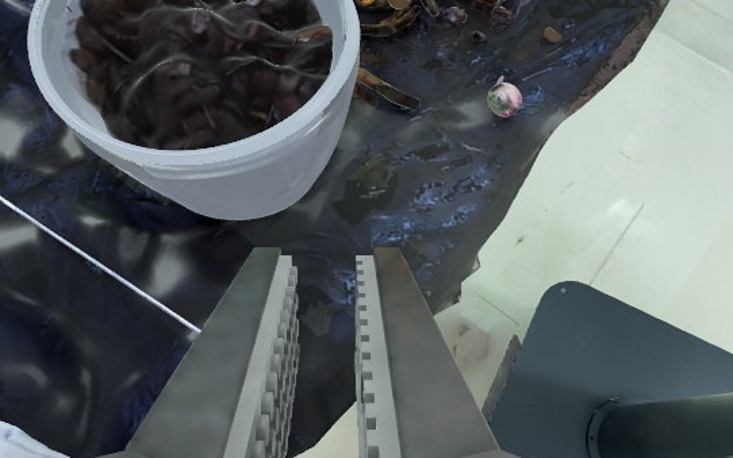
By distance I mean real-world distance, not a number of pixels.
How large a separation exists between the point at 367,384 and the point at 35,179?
0.336 m

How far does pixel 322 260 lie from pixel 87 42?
163mm

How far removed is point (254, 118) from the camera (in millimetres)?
256

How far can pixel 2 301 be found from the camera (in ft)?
0.933

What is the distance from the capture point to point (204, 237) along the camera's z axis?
317 millimetres

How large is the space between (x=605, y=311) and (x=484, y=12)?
0.942 metres

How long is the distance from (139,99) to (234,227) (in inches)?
3.78

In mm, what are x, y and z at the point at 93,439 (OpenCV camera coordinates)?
(-139, 108, 275)

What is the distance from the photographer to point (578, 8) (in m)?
0.394

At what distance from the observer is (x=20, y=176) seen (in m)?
0.327

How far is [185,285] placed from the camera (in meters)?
0.304

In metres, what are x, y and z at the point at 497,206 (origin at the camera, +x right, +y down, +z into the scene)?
(0.079, -0.014, 0.341)

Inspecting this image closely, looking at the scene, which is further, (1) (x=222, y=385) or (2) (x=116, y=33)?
(2) (x=116, y=33)

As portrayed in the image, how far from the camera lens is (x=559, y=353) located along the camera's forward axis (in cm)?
113.9

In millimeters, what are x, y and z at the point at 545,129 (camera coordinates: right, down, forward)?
(114, -64, 361)

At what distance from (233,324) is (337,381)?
235mm

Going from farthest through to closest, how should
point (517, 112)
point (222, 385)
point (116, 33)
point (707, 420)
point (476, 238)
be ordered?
point (707, 420) > point (517, 112) > point (476, 238) > point (116, 33) > point (222, 385)

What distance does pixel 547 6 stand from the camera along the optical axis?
0.395 m

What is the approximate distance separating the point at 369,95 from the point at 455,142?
62 millimetres

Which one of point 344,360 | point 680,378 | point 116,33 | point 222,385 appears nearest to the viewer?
point 222,385

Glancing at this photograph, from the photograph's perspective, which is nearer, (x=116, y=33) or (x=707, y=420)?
(x=116, y=33)

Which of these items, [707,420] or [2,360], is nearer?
[2,360]

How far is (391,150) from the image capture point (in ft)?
1.154
